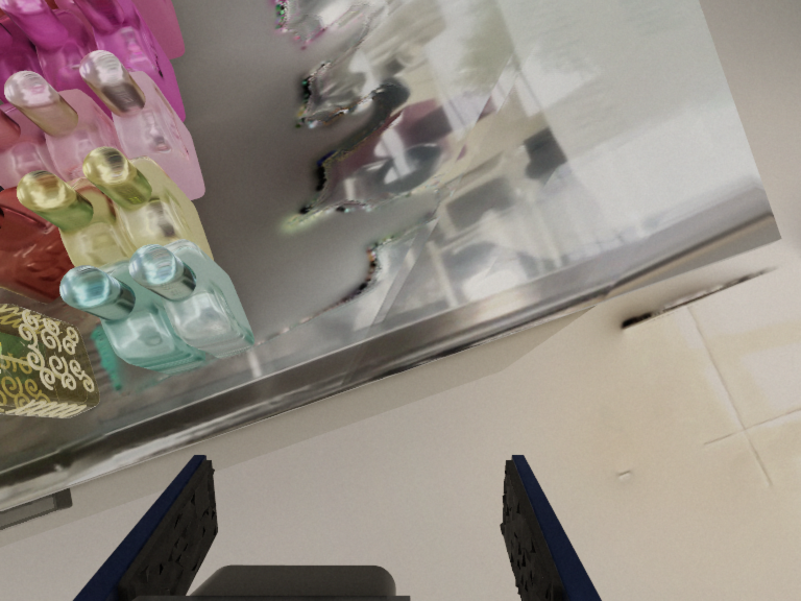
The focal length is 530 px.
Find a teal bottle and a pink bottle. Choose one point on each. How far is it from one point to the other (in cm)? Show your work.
Teal bottle: at (218, 329), depth ≈ 29.3 cm
Pink bottle: at (145, 127), depth ≈ 31.1 cm
Difference in the image plane ≈ 12.8 cm
Depth difference = 31.1 − 29.3 = 1.8 cm
Total distance = √(difference in the image plane² + depth difference²) = √(12.8² + 1.8²) = 12.9 cm
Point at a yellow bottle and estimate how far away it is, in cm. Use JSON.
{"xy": [171, 217], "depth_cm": 30.5}
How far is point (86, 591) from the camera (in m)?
0.106
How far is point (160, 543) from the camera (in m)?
0.123
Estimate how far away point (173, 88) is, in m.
0.386
